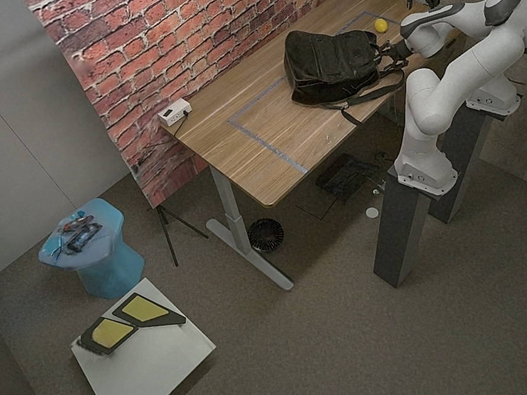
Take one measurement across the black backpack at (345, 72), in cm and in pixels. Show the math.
Real size ≈ 51.0 cm
Edge pixels: (284, 47), (391, 91)
Apparent size = √((391 - 284)² + (91 - 47)²) = 116 px
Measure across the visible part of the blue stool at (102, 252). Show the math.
Real size ≈ 54.7 cm
Edge pixels: (60, 222), (139, 279)
Apparent size = √((139 - 60)² + (279 - 222)²) = 97 px
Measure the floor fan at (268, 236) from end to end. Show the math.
Real size ≈ 21.2 cm
Edge pixels: (249, 227), (282, 243)
Apparent size = √((282 - 249)² + (243 - 227)²) = 37 px
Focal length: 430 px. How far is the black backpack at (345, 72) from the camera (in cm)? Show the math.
Depth = focal length · real size / apparent size = 430 · 51.0 / 116 = 189.1 cm
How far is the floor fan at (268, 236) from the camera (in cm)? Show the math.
Depth = focal length · real size / apparent size = 430 · 21.2 / 37 = 246.4 cm
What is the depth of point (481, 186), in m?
2.55
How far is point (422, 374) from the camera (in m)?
1.96
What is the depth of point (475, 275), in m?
2.22
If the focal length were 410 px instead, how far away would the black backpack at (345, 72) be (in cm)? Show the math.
Depth = focal length · real size / apparent size = 410 · 51.0 / 116 = 180.3 cm
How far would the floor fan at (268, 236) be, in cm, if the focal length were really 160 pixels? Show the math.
Depth = focal length · real size / apparent size = 160 · 21.2 / 37 = 91.7 cm
